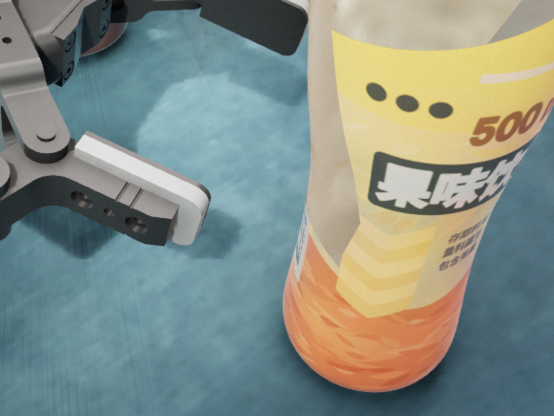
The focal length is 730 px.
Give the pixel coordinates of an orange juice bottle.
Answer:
[449, 87]

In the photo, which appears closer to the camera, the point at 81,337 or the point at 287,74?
the point at 81,337

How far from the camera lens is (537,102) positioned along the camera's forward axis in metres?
0.166

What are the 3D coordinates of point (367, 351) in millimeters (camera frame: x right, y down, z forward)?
(31, 49, 247)

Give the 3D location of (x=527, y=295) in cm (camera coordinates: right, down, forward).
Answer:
(10.5, 3.7, 30.3)

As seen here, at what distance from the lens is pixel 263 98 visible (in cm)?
37.6

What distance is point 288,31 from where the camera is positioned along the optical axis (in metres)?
0.256

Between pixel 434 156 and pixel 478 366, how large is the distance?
0.450 feet

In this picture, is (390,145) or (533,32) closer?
(533,32)

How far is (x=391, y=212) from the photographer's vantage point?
0.638 feet

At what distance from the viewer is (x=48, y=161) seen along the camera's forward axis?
0.189 metres

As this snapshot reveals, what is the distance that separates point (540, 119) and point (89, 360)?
0.187 meters

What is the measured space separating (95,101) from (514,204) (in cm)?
21.1

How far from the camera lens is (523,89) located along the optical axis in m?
0.159

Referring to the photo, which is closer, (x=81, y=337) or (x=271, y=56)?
(x=81, y=337)

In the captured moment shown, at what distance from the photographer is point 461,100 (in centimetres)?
15.8

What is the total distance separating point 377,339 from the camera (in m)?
0.241

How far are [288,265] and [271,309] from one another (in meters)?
0.023
